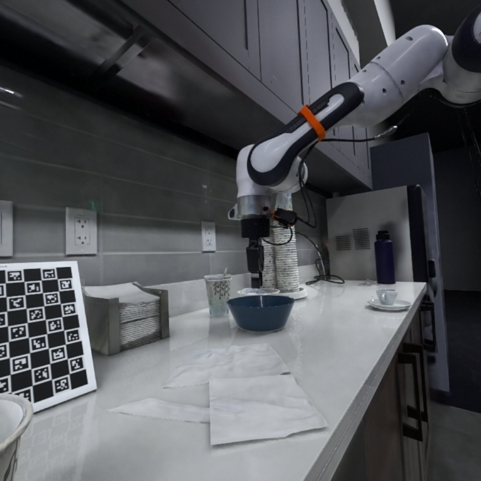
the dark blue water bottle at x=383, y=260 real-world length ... 239 millimeters
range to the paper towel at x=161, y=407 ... 325 millimeters
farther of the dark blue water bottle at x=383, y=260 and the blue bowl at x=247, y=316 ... The dark blue water bottle
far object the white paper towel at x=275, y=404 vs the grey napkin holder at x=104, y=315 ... The grey napkin holder
